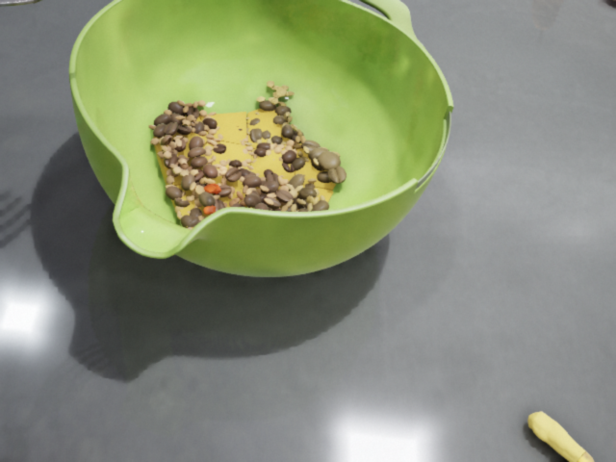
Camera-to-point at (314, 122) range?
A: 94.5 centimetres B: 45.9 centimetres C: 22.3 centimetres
B
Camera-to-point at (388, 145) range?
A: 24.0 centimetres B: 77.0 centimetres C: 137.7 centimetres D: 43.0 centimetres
D
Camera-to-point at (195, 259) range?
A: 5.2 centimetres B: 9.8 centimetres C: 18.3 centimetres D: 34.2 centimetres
D
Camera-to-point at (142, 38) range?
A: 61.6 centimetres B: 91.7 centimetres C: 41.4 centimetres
C
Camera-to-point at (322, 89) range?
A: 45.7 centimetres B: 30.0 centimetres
A
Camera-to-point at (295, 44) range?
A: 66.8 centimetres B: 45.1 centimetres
B
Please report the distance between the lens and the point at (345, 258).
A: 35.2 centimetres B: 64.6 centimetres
A
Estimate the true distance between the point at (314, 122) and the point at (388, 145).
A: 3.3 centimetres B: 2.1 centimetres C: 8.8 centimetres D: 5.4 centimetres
D
